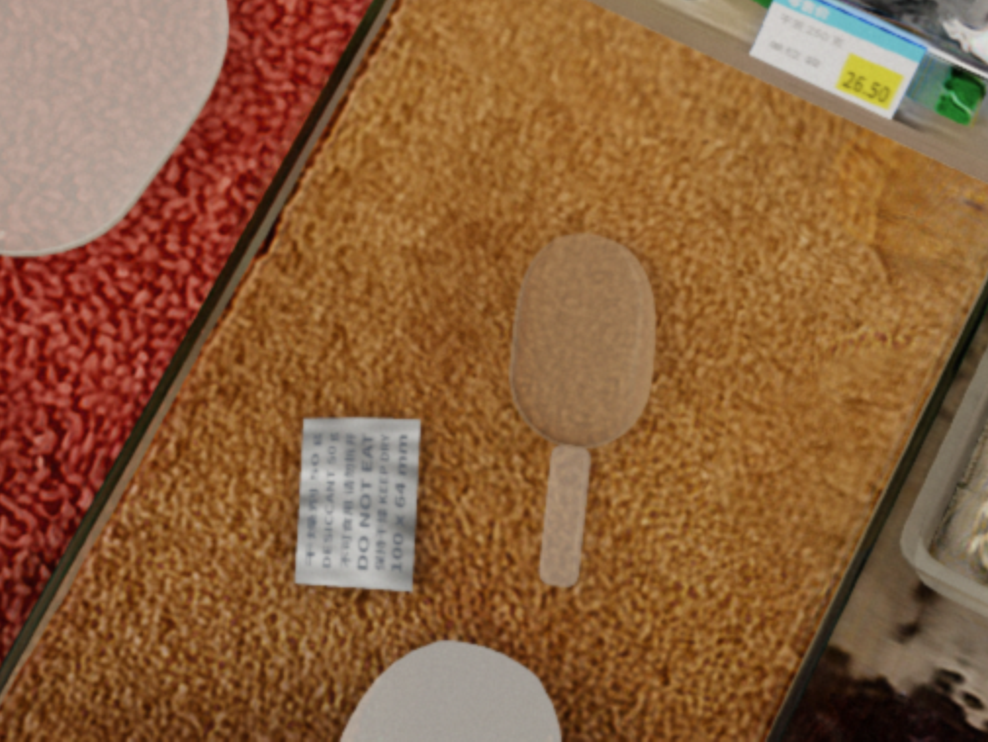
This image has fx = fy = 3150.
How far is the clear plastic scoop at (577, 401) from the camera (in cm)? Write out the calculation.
True size: about 20.5 cm
Opposite edges: (561, 586), (593, 235)
Apparent size = sqrt((593 - 561)^2 + (586 - 235)^2) = 352 px
Distance from the camera = focal length * true size / apparent size = 3150 * 20.5 / 352 = 183.5 cm
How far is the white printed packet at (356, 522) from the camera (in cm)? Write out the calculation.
True size: about 10.0 cm
Opposite edges: (353, 587), (362, 417)
Apparent size = sqrt((362 - 353)^2 + (587 - 417)^2) = 170 px
Distance from the camera = focal length * true size / apparent size = 3150 * 10.0 / 170 = 185.3 cm
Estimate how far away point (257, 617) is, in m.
1.76
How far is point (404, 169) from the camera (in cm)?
184.9
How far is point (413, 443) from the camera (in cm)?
179.2
